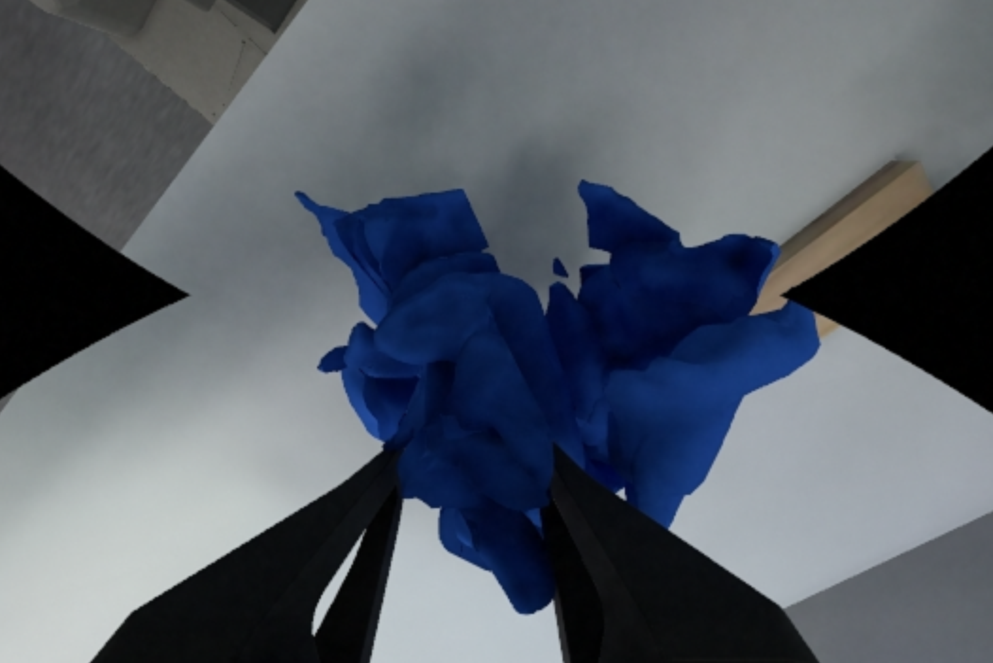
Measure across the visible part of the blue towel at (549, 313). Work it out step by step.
Real size: about 14.3 cm
Edge pixels: (371, 434), (674, 230)
Size in pixels = sqrt((674 - 371)^2 + (434 - 230)^2) = 365 px
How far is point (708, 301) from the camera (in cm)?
11.0
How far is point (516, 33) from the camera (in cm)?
20.1
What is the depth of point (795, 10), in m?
0.203
